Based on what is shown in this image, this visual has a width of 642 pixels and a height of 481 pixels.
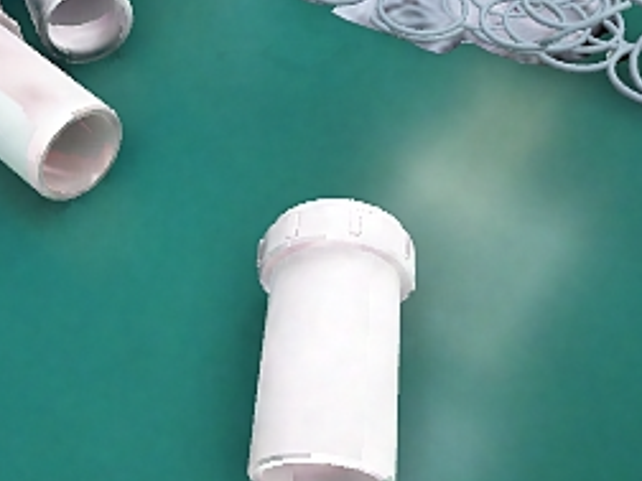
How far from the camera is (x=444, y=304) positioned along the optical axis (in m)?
0.176

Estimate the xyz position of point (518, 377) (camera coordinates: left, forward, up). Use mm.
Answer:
(-38, 165, -27)

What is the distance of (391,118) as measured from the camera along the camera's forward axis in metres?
0.211

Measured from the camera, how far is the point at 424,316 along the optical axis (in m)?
0.174

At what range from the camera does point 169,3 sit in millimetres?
239

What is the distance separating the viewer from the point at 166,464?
151 mm

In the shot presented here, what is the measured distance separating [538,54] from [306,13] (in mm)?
63

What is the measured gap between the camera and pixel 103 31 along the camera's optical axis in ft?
0.736

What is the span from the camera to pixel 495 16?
0.756 feet

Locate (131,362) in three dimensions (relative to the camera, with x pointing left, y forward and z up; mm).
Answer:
(39, 165, -25)

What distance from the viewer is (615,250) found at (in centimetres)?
18.6

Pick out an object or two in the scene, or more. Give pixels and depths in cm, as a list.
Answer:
- white fitting (340,324): 14.1 cm
